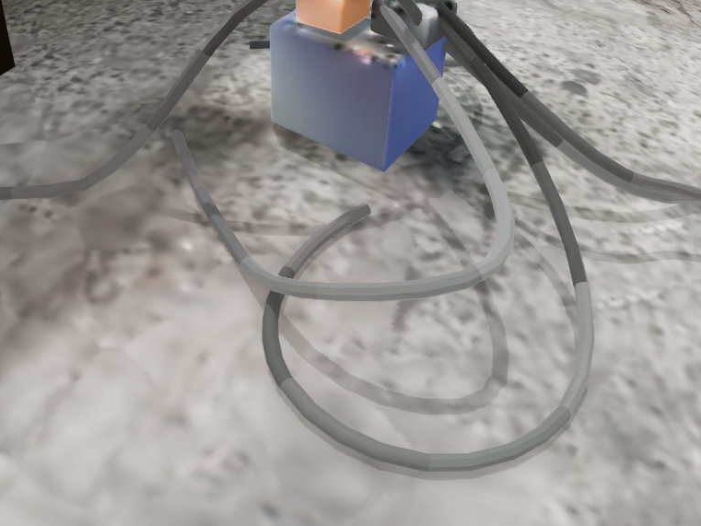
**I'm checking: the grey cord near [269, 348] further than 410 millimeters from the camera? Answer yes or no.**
No

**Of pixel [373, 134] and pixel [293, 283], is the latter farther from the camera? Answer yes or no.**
No

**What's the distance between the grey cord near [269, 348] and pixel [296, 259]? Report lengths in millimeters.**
58

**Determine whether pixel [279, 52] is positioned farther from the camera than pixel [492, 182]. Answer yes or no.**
Yes

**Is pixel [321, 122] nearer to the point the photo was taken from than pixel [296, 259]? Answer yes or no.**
No

